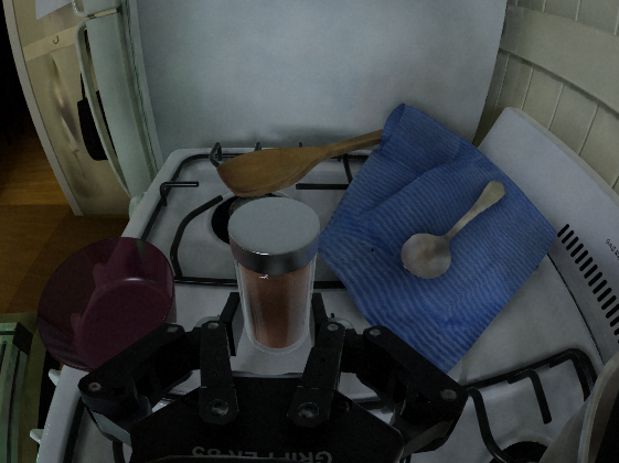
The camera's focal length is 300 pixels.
Operator: Along the hand's own axes, what displacement gets it to the wooden spatula at [258, 167] (inches)? Answer in a sentence.
Robot: Along the gripper's own axes, the wooden spatula at [258, 167] is offset from the fingertips by 1.0 inches left, 3.0 inches up and 6.7 inches forward.
